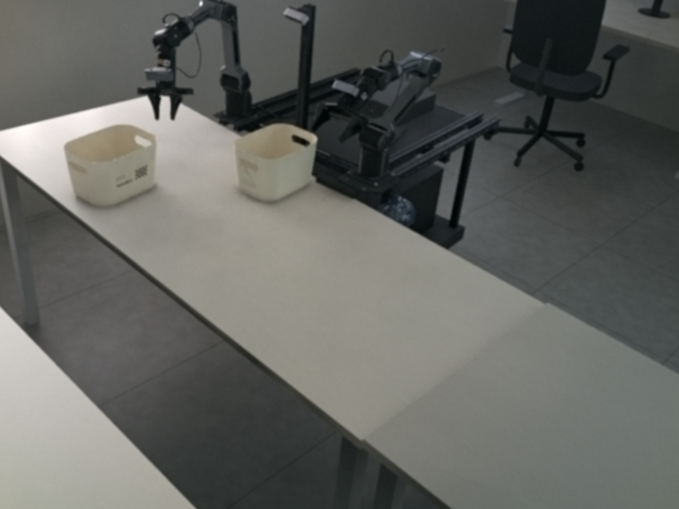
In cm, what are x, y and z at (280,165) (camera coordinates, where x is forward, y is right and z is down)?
(215.3, -17.1, -25.8)

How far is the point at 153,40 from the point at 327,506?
1.474 metres

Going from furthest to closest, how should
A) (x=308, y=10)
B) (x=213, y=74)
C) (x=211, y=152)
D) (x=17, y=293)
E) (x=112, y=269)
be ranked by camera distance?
(x=213, y=74), (x=112, y=269), (x=17, y=293), (x=211, y=152), (x=308, y=10)

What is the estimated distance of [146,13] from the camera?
3.389 m

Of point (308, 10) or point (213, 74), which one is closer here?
point (308, 10)

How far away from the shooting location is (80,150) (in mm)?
2150

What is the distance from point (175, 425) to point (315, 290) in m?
0.884

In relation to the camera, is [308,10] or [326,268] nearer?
[326,268]

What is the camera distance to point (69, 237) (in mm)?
3304

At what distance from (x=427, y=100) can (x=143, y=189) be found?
3.958 feet

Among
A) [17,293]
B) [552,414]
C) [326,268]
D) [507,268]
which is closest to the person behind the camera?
[552,414]

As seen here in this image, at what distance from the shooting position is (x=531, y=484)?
4.609 ft

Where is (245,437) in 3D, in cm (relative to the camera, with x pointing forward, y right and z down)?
(242.8, -30.7, 59.8)

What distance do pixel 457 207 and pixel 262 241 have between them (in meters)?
1.298

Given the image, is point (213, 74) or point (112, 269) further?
point (213, 74)

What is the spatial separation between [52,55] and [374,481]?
86.72 inches

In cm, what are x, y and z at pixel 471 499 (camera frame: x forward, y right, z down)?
(136.2, 24.1, 44.9)

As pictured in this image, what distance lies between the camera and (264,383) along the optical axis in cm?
264.3

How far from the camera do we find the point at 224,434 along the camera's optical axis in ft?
7.982

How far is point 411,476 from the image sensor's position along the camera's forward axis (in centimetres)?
139.5

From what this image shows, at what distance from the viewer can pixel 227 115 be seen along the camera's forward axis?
2.612 m

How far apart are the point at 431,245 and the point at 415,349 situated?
462 millimetres

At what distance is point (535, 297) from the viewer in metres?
3.243
